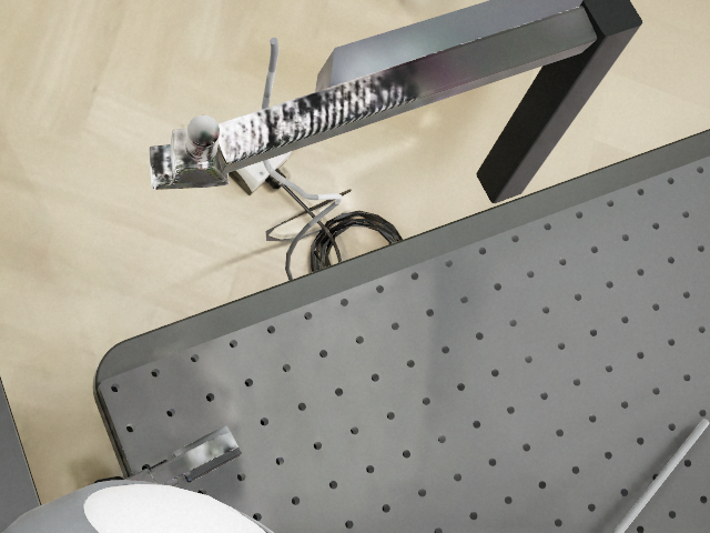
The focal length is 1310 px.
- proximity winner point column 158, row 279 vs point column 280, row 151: Point column 280, row 151
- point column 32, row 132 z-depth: 1786 mm
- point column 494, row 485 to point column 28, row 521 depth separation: 569 mm
